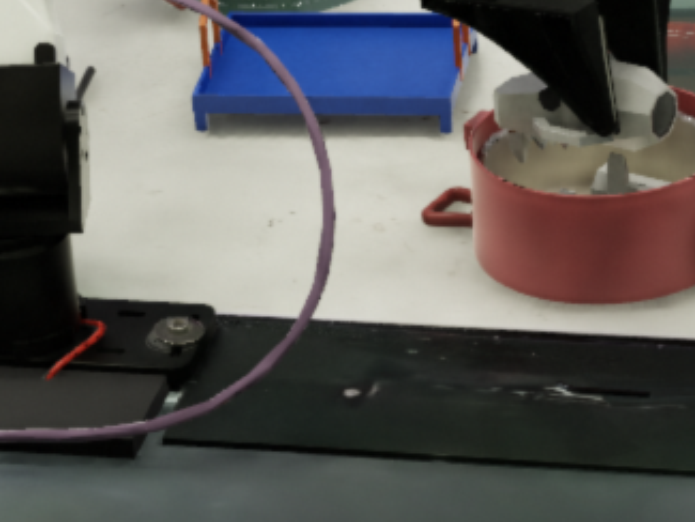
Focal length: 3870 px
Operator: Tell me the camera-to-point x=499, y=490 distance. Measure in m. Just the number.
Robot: 1.93
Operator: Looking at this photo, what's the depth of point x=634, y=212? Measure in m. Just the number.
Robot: 2.06
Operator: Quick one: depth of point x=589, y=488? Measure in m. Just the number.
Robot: 1.93
